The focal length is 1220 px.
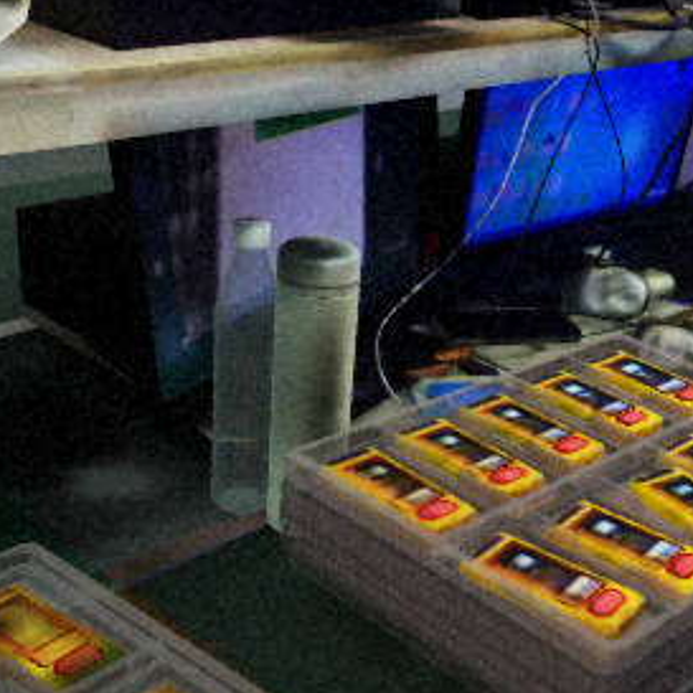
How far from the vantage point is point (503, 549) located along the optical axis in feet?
2.978

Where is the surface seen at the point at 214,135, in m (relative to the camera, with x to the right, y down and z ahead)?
(-0.111, -0.178, 1.095)

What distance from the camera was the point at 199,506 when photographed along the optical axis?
44.79 inches

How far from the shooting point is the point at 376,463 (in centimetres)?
101.7

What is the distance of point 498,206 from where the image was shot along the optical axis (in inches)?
56.98

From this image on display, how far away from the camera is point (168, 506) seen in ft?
3.722

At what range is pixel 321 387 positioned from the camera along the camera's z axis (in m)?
1.025

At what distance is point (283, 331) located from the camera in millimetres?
1018

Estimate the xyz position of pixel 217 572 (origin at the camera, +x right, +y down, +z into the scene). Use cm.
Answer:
(-10.8, 19.3, 103.5)

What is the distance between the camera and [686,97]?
1.629 m

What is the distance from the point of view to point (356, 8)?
108.7 centimetres
